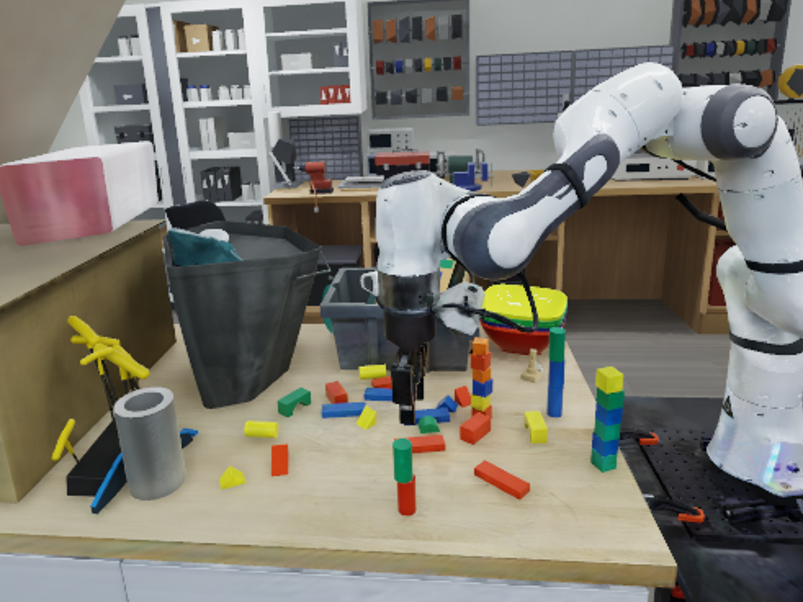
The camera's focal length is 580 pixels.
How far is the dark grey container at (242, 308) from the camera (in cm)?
125.5
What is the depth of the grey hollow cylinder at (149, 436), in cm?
95.1
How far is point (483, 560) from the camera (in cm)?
81.8
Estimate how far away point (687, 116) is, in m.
0.827
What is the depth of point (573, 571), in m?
0.806
